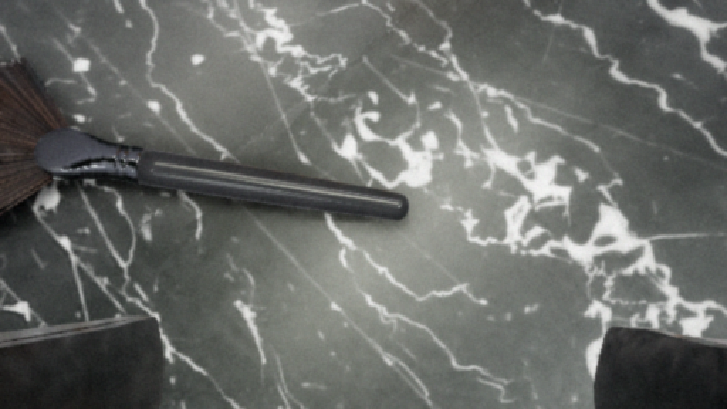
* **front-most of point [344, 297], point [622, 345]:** point [622, 345]
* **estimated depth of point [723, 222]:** 13.6 in
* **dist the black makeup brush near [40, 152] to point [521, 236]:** 7.8 in
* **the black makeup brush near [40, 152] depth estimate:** 13.2 in
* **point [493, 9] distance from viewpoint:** 14.3 in
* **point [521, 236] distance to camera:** 13.5 in
